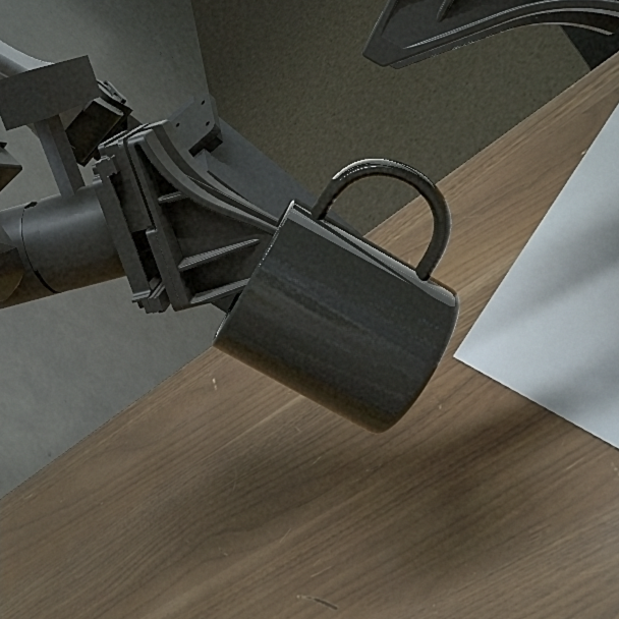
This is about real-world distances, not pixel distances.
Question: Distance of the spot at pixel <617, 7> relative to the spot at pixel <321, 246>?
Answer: Around 0.171 m.

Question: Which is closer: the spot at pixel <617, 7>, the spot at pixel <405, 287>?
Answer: The spot at pixel <617, 7>.

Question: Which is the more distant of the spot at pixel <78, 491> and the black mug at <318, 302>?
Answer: The spot at pixel <78, 491>.

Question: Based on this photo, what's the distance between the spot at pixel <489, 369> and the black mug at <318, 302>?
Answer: Around 0.207 m.

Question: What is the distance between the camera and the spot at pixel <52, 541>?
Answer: Around 0.852 m.

